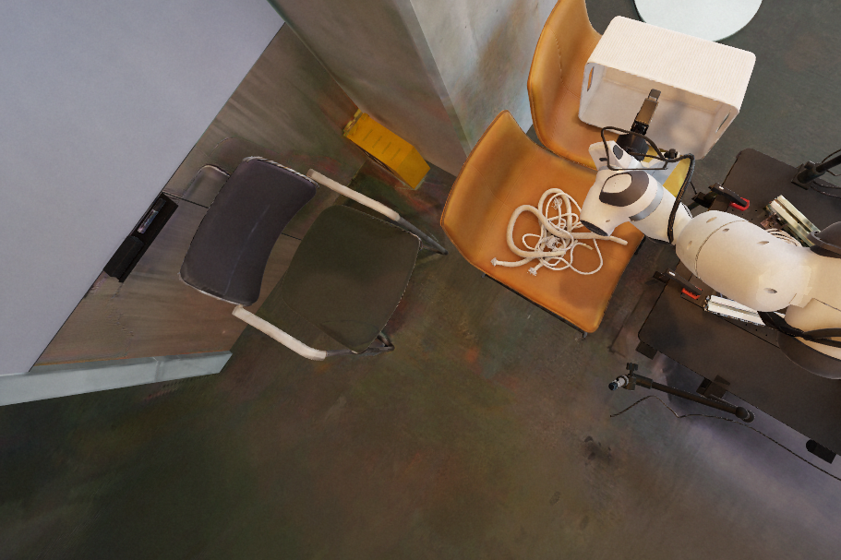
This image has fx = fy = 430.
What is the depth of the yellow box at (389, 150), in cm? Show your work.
Actual size ≈ 40.2 cm
Edges: (353, 125), (424, 175)
Apparent size = √((424 - 353)² + (175 - 125)²) = 87 px
Distance from the camera = focal length × actual size / apparent size = 430 × 40.2 / 87 = 198.7 cm
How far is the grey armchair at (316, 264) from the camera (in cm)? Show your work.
Actual size ≈ 70.3 cm
Edges: (210, 205), (395, 309)
Apparent size = √((395 - 210)² + (309 - 205)²) = 212 px
Distance from the camera = focal length × actual size / apparent size = 430 × 70.3 / 212 = 142.6 cm
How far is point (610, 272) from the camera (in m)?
1.26
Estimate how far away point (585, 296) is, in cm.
124.6
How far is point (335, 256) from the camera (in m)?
1.69
